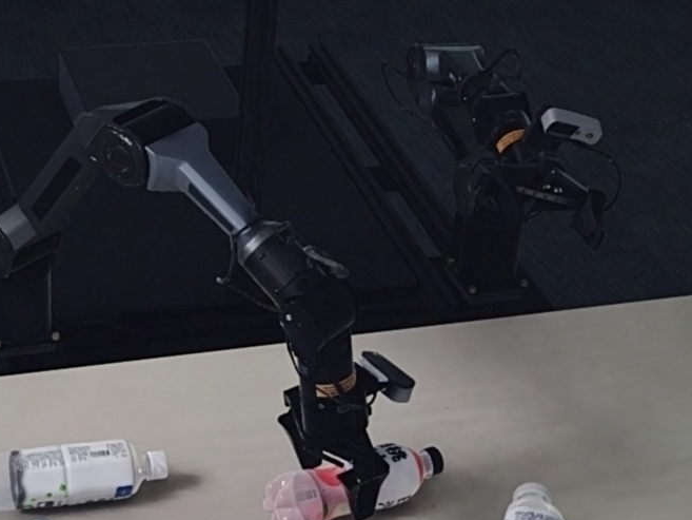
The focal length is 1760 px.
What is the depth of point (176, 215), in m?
2.427
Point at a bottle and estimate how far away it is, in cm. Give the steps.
Position in the image: (42, 467)
Edge pixels: (57, 445), (63, 505)
Size in pixels = √((63 - 57)² + (505 - 445)²) = 60 px
True size ≈ 6.4 cm
Depth = focal length · true size / size in pixels = 1760 · 6.4 / 60 = 187.7 cm
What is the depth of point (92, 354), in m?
2.232
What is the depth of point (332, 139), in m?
2.626
